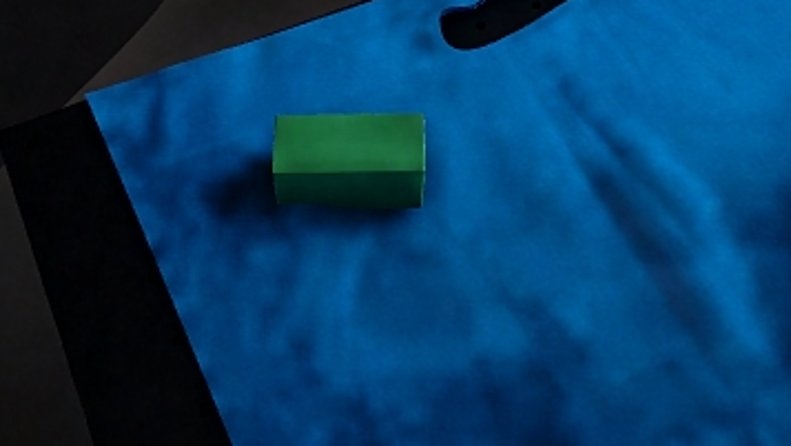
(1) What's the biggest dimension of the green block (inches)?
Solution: 2 inches
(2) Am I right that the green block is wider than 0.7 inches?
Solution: yes
